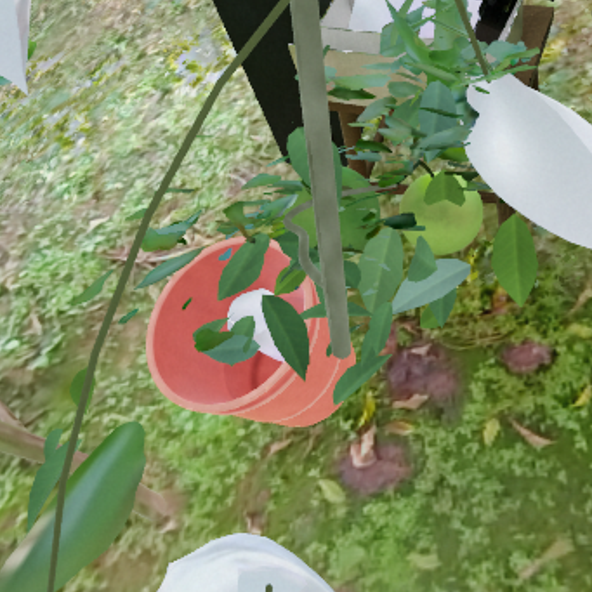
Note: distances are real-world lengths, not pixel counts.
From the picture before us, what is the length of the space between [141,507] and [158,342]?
333 mm

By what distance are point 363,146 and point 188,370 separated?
2.307 ft

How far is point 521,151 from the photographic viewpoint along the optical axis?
305mm

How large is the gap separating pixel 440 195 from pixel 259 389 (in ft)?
1.58

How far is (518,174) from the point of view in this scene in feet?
1.05

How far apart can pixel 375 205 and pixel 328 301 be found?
0.25 m

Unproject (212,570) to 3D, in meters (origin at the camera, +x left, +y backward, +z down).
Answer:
(0.032, -0.249, 0.109)

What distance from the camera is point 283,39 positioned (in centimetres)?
101.0

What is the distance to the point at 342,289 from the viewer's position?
14.7 cm

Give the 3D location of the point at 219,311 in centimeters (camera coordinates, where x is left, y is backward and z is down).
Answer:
(12.7, -109.0, 2.8)

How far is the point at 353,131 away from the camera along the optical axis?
94.3 centimetres

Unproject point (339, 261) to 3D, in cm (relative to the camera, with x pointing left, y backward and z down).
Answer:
(-1.1, -14.4, -0.8)

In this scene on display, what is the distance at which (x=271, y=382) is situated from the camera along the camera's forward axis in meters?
0.85

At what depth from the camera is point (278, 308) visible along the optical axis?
0.40 m

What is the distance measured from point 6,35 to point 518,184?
10.45 inches

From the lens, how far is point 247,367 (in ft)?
3.81

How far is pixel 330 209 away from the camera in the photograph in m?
0.14
